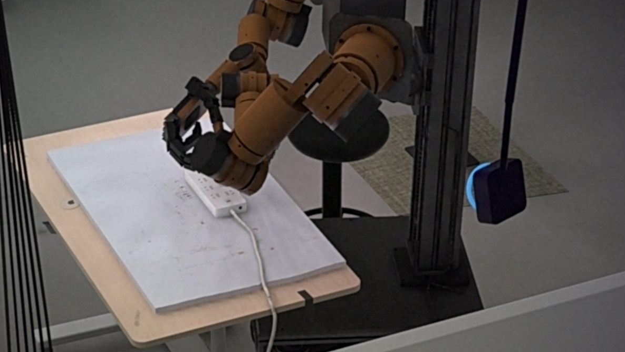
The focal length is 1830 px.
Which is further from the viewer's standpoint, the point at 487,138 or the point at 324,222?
the point at 487,138

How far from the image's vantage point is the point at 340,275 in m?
4.48

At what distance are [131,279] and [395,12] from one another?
90.8 cm

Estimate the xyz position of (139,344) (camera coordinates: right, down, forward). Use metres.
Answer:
(-0.400, 0.390, 4.226)

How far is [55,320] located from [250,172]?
4.649ft

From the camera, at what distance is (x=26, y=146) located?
4958 millimetres

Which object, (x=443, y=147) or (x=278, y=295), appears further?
(x=443, y=147)

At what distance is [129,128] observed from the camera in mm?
5060

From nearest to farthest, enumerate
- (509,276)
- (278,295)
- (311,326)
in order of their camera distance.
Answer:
1. (278,295)
2. (311,326)
3. (509,276)

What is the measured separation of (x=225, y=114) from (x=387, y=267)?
5.427 feet

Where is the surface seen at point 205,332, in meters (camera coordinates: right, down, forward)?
(-0.312, 0.458, 5.350)

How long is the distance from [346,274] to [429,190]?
0.40 metres

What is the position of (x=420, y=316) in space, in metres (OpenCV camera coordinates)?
(0.282, 0.366, 4.766)

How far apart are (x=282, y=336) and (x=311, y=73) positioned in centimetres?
93.8

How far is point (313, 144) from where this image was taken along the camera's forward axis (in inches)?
207.06

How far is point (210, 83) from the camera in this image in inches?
187.09

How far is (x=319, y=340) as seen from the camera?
471.4 centimetres

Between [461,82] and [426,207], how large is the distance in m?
0.36

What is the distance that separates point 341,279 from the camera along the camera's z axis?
14.640 ft

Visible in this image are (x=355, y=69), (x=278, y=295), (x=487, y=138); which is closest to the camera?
(x=355, y=69)

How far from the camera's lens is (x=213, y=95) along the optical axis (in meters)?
4.65

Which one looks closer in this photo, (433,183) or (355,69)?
(355,69)

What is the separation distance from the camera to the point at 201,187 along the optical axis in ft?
15.49
